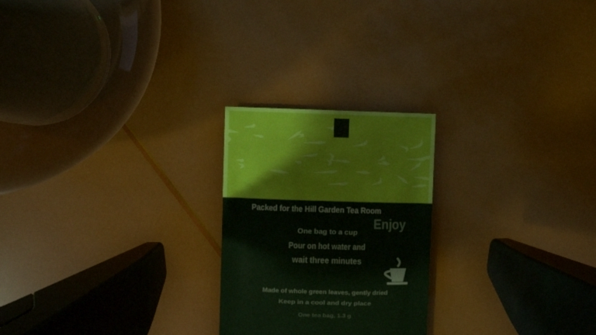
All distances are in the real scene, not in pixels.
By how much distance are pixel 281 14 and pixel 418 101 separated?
51mm

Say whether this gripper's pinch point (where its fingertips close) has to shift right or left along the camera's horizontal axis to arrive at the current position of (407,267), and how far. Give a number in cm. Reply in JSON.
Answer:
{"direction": "right", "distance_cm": 2.6}

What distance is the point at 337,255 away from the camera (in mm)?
123

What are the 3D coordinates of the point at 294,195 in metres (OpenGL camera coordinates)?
(-0.001, -0.008, -0.123)

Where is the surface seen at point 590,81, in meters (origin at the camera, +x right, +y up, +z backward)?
(0.093, 0.027, -0.129)

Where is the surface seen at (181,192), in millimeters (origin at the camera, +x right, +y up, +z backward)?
(-37, -8, -128)

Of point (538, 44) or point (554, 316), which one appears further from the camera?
point (538, 44)

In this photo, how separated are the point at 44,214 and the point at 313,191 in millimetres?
84

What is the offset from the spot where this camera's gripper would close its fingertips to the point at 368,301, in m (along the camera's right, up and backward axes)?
(0.014, -0.016, -0.016)

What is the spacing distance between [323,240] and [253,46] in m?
0.064

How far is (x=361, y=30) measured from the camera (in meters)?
0.127

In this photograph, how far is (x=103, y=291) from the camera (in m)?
0.077

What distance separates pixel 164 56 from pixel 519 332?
0.122 metres

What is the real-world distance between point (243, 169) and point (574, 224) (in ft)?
0.351

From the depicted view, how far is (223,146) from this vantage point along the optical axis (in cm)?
12.7

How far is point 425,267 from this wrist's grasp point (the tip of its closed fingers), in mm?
37

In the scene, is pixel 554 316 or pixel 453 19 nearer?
pixel 554 316

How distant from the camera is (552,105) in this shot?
12.9cm

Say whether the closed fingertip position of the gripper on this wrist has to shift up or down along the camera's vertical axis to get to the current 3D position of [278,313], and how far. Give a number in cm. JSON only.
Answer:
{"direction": "down", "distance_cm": 2.0}

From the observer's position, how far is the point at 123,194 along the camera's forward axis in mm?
127

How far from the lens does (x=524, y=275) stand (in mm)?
92

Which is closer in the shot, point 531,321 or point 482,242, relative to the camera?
point 531,321

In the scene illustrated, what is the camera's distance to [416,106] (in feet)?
0.421

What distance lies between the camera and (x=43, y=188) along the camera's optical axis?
12.7 cm

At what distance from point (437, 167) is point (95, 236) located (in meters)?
0.110
